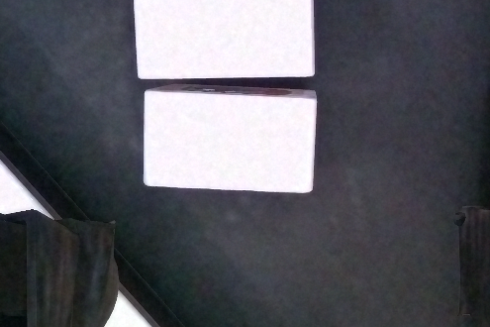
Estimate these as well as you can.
fingers to the white block at 200,16 forward along the gripper's axis:
5.6 centimeters
planar fingertip move to the white block at 200,16:
2.0 centimeters to the left, then 2.9 centimeters up
pixel 344,314 depth (from camera):
20.7 centimeters
lateral correction for pixel 45,147:
left
lateral correction for pixel 344,314:
right
TCP vertical move in camera frame for pixel 344,314:
down
